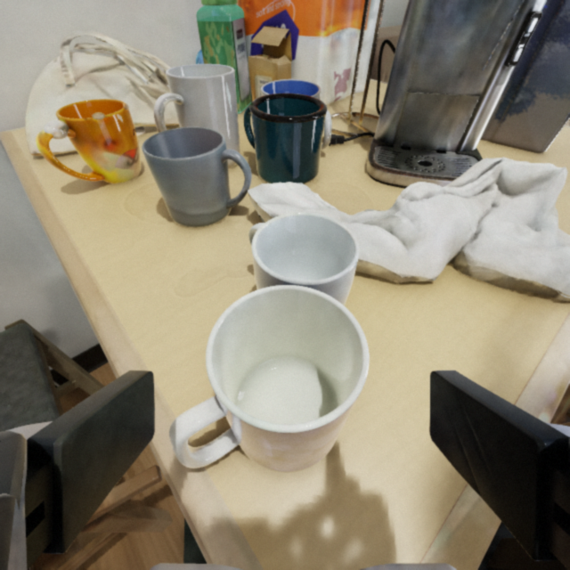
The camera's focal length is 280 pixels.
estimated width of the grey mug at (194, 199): 0.099 m
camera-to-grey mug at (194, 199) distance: 0.319 m
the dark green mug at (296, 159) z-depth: 0.389 m
